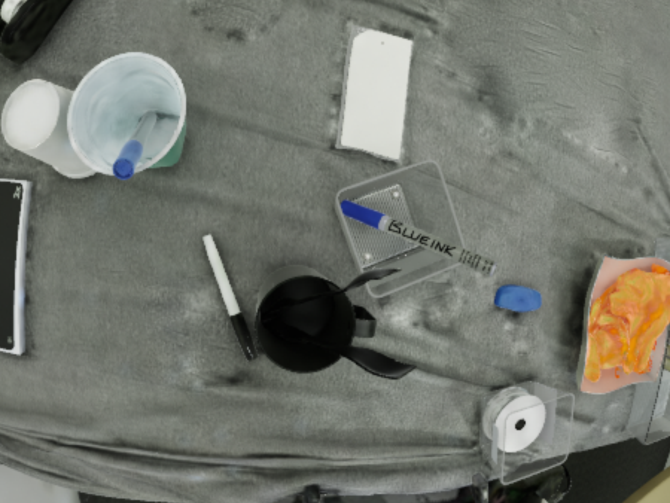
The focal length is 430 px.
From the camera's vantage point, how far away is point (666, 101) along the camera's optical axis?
1.709 ft

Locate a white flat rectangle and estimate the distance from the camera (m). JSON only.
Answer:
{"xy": [367, 67], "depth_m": 0.425}

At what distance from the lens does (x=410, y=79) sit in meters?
0.446

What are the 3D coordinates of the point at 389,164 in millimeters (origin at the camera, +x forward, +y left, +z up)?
(449, -58, 94)

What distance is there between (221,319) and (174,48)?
0.969 ft

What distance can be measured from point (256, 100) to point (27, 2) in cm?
28.2

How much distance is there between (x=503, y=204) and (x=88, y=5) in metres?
0.538

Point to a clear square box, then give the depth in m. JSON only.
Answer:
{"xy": [505, 468], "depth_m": 0.447}

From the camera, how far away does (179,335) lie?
1.389 feet

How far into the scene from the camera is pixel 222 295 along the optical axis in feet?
1.377

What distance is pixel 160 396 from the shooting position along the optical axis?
0.423m

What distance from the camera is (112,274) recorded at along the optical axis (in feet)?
1.338

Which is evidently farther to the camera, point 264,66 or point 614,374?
point 614,374

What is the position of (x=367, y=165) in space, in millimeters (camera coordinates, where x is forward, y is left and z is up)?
(445, -34, 91)

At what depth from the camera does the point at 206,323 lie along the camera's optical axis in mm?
428

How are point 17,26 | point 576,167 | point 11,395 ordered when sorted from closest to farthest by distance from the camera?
point 17,26
point 11,395
point 576,167

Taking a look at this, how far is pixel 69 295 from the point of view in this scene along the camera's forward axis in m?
0.399

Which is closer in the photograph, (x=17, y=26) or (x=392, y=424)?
(x=17, y=26)

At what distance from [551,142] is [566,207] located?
0.283ft
